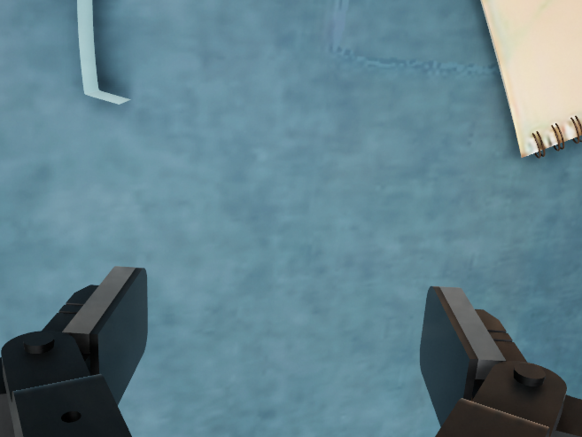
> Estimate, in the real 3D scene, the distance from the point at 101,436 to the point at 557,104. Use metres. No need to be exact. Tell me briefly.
About 0.26 m, straight-line.
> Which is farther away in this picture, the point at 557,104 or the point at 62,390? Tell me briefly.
The point at 557,104, by depth.
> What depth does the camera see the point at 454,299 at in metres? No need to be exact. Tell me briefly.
Estimated at 0.14 m.
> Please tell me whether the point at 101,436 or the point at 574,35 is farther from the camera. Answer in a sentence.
My answer is the point at 574,35.
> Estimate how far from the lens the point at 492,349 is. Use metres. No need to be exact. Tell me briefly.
Close to 0.12 m.
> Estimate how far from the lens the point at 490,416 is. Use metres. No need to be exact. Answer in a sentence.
I'd estimate 0.09 m.
